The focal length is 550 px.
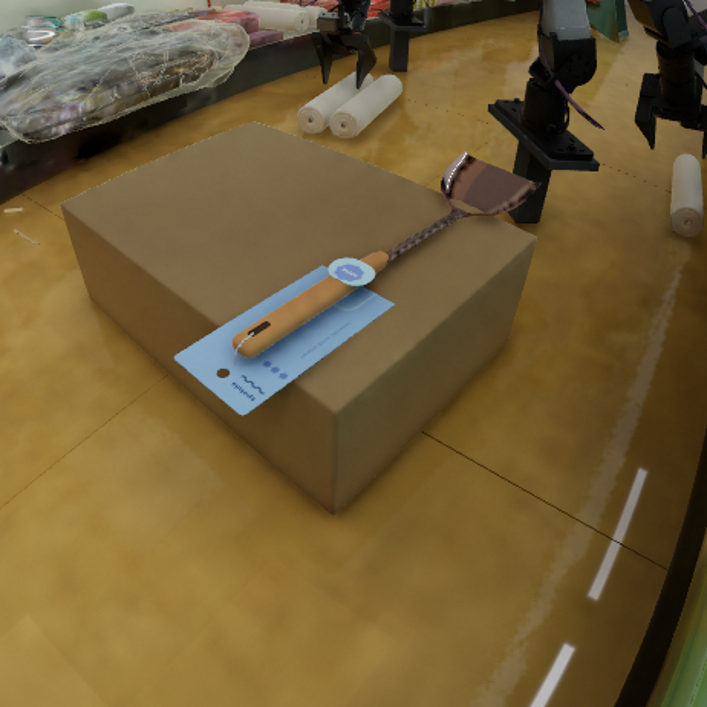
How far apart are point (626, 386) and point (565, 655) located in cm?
32.0

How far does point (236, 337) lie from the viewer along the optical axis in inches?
14.71

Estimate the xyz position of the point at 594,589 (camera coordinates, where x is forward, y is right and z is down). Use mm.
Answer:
(410, 207, 201)

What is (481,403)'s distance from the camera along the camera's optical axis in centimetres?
55.4

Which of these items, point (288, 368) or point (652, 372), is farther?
point (652, 372)

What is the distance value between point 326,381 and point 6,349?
1.483 feet

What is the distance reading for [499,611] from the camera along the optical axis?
399mm

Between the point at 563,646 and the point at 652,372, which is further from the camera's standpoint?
the point at 652,372

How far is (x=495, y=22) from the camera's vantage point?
206.8 cm

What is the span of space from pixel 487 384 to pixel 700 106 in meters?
0.569

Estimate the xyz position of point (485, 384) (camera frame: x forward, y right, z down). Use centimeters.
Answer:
(57.2, 14.0, 3.3)

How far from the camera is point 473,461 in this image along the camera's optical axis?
0.503 metres

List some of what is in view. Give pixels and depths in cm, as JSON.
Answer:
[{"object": "white roll", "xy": [681, 193], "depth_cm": 82.4}, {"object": "blue carded spatula", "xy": [289, 329], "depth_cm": 39.0}, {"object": "cardboard box", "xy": [159, 239], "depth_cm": 48.9}]

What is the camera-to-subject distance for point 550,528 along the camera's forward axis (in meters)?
0.453

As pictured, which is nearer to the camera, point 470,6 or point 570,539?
point 570,539

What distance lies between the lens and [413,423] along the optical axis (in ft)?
1.614

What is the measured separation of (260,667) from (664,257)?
2.607 feet

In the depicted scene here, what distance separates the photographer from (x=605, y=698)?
34.2 cm
